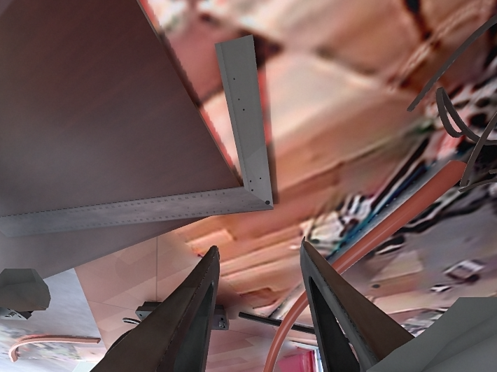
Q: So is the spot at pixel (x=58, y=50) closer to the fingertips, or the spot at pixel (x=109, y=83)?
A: spot at pixel (x=109, y=83)
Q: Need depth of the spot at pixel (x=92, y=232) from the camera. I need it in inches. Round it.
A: 10
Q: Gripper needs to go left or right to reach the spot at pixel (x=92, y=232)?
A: left
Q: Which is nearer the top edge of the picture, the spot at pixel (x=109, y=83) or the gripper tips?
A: the spot at pixel (x=109, y=83)
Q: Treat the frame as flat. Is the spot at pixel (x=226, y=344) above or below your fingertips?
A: below
